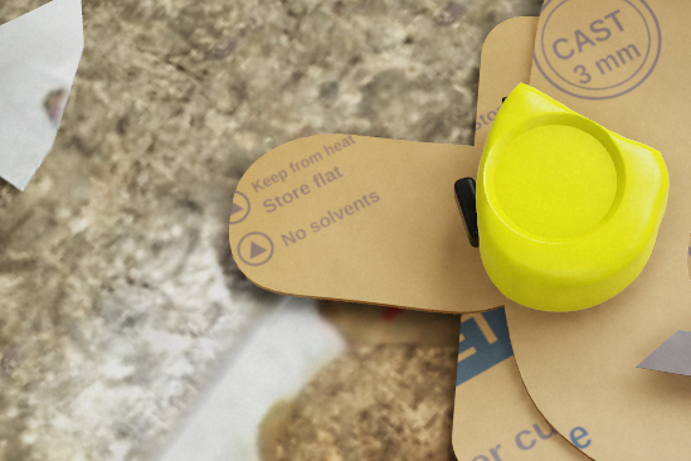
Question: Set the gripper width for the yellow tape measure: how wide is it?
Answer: 75 mm.

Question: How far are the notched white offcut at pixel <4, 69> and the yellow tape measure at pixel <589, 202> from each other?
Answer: 256 mm.

